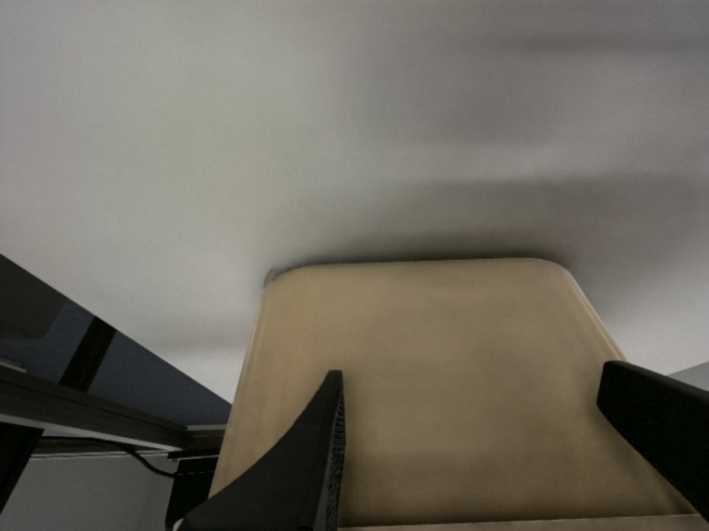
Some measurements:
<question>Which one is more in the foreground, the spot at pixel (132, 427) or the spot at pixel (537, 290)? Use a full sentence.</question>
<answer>Weighing the spot at pixel (132, 427) against the spot at pixel (537, 290) for camera distance, the nearer is the spot at pixel (537, 290).</answer>
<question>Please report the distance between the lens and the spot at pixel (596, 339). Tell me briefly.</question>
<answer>The spot at pixel (596, 339) sits 14.8 centimeters from the camera.</answer>
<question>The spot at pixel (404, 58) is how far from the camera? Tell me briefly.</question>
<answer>The depth of the spot at pixel (404, 58) is 9.6 centimeters.</answer>
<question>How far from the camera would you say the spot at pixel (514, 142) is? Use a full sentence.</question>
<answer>The spot at pixel (514, 142) is at a depth of 12.2 centimeters.</answer>
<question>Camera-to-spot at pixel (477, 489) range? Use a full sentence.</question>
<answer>Along the camera's viewing axis, the spot at pixel (477, 489) is 10.7 centimeters out.</answer>
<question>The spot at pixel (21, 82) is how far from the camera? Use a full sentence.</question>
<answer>Along the camera's viewing axis, the spot at pixel (21, 82) is 9.9 centimeters out.</answer>
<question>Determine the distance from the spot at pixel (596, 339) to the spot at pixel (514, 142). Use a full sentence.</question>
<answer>The segment joining the spot at pixel (596, 339) and the spot at pixel (514, 142) has a length of 10.8 centimeters.</answer>
